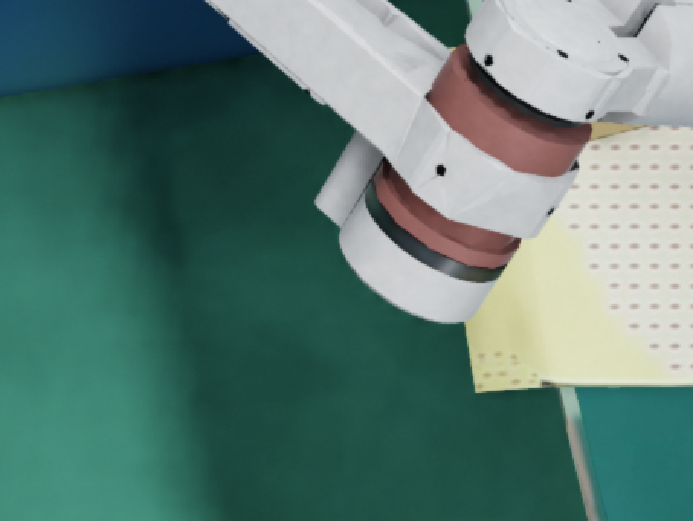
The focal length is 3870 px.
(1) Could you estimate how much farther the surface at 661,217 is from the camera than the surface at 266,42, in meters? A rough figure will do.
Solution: Close to 0.23m.
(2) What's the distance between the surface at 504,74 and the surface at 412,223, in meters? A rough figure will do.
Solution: I get 0.05m.
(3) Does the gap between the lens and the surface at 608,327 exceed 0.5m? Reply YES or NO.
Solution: YES
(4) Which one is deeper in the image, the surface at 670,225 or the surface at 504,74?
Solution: The surface at 670,225 is further.
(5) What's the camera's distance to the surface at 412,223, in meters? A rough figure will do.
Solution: About 1.09m.
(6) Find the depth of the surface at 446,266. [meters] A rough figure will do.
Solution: About 1.09m.
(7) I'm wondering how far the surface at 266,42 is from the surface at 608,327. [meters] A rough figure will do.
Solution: Around 0.27m, point to point.
